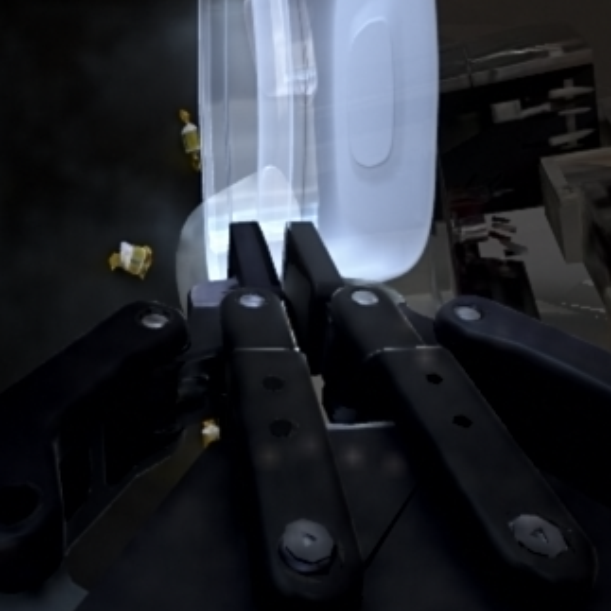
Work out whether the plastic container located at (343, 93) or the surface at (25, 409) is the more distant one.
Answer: plastic container located at (343, 93)
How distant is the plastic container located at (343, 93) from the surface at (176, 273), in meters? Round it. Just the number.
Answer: 0.33
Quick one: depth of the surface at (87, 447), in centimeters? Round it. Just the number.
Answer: 10
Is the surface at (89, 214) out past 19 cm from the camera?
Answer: Yes
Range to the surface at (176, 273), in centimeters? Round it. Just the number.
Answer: 48
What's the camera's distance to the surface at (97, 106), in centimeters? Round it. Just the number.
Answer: 40
